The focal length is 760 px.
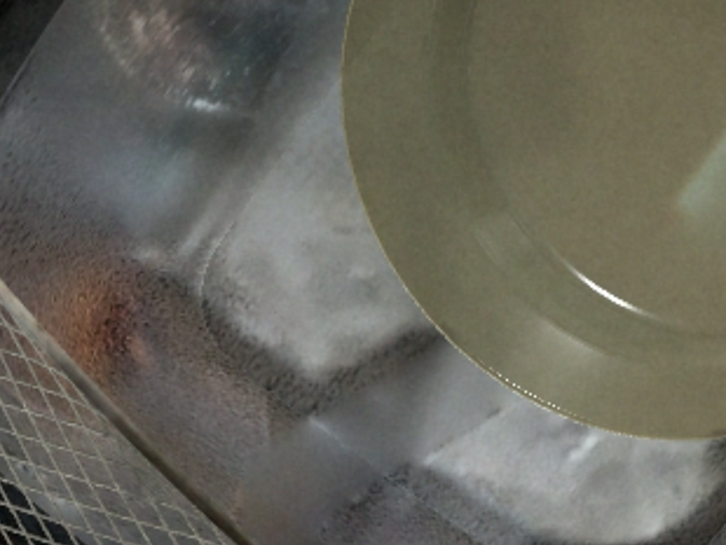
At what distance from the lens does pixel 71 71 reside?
169 mm

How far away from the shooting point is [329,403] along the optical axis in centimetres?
25.3

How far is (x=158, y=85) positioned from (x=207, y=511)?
132 mm

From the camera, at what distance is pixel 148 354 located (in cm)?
25.1

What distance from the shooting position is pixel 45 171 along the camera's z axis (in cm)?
18.6

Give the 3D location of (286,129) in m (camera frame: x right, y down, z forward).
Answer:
(-0.026, -0.047, 0.248)

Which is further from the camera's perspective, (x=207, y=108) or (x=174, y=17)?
(x=207, y=108)

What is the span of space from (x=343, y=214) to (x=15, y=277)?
0.347 feet

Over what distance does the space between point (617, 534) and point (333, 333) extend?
0.123 metres

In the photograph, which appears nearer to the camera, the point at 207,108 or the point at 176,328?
the point at 207,108

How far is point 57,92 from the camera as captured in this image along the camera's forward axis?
0.170 meters

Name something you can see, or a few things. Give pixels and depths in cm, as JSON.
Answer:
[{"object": "wire mesh utensil", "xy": [80, 382], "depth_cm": 11.7}, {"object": "beige plate", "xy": [542, 8], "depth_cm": 20.5}]

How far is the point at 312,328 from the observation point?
25.2 cm

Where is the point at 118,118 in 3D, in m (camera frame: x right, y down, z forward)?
(-0.068, -0.043, 0.199)

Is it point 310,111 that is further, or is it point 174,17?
point 310,111

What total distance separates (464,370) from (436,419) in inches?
0.76

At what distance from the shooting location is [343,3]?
0.240 m

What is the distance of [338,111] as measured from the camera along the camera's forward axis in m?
0.246
